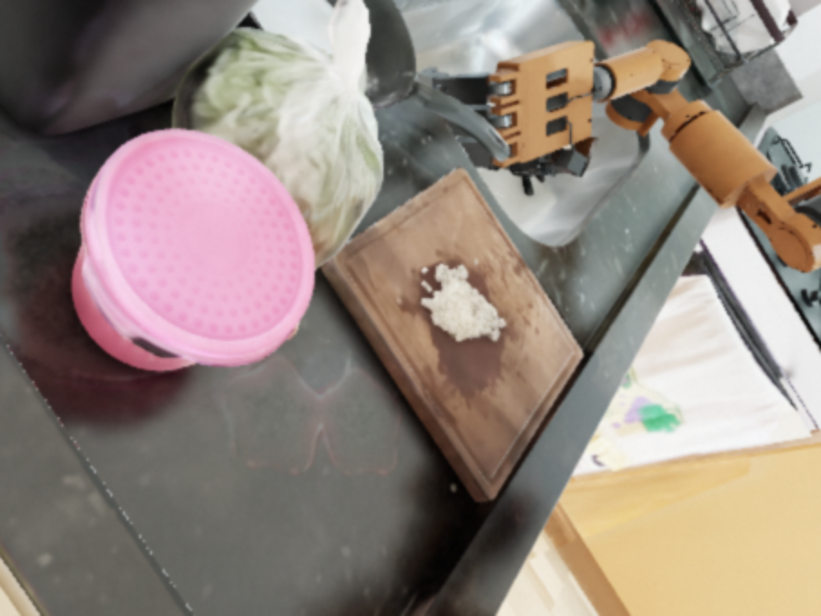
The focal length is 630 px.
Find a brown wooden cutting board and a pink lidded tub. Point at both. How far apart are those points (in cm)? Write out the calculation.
Brown wooden cutting board: at (375, 271), depth ~ 51.6 cm
Pink lidded tub: at (143, 344), depth ~ 30.3 cm
Difference across the image ~ 13.9 cm
Depth difference = 51.6 - 30.3 = 21.3 cm
Distance = sqrt(difference across the image**2 + depth difference**2) = sqrt(13.9**2 + 21.3**2) = 25.4 cm
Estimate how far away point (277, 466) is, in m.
0.419
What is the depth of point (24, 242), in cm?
37.1
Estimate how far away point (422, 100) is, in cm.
60.7
